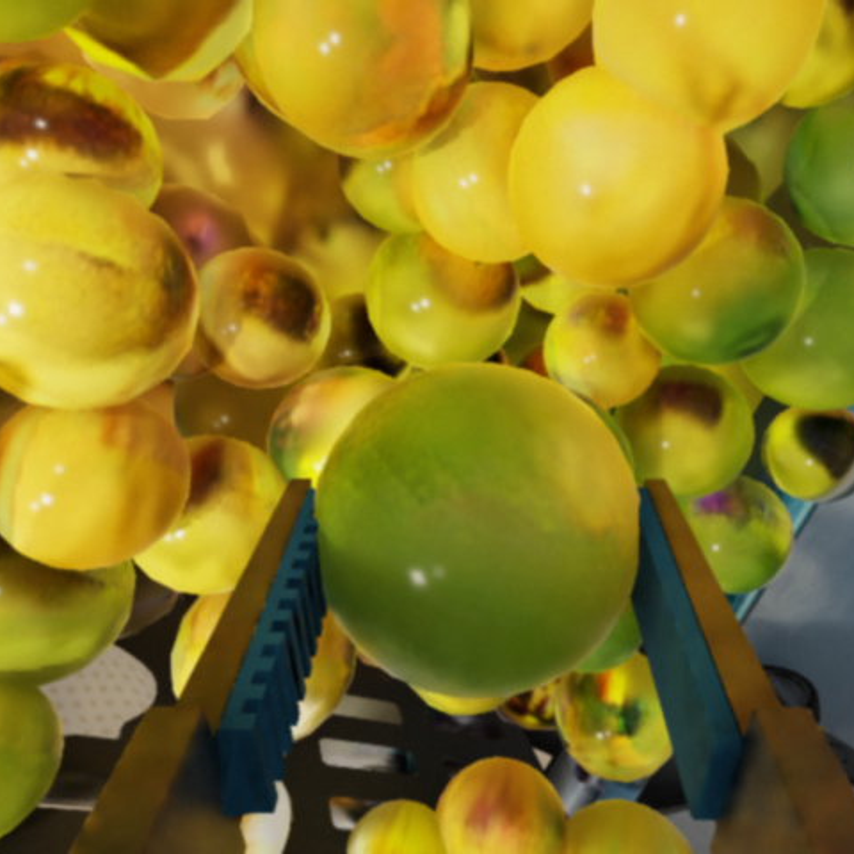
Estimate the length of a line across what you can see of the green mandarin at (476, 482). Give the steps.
Actual size ≈ 5.2 cm
Edges: (476, 362), (476, 699)
Size in pixels = 699 - 362 = 337 px
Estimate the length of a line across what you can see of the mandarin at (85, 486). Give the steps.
Actual size ≈ 3.6 cm
Edges: (82, 409), (90, 569)
Size in pixels = √((90 - 82)² + (569 - 409)²) = 160 px
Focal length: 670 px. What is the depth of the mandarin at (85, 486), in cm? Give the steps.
Depth = focal length × actual size / size in pixels = 670 × 3.6 / 160 = 15.1 cm
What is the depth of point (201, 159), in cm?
22.9
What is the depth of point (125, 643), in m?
0.24
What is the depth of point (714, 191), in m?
0.14
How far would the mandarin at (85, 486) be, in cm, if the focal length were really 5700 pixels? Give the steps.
Depth = focal length × actual size / size in pixels = 5700 × 3.6 / 160 = 128.2 cm
